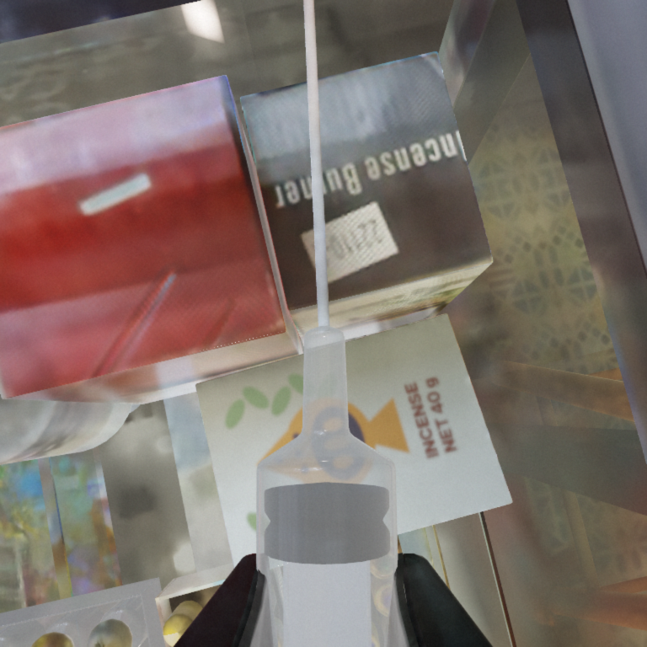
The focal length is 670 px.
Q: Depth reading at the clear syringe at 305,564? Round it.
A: 8 cm
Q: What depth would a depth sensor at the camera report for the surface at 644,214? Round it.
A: 14 cm
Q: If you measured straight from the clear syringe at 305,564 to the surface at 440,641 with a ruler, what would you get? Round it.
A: 2 cm
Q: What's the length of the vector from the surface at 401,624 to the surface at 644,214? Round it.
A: 11 cm
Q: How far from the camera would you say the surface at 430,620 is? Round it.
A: 7 cm
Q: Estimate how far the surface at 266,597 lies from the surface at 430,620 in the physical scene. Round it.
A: 2 cm
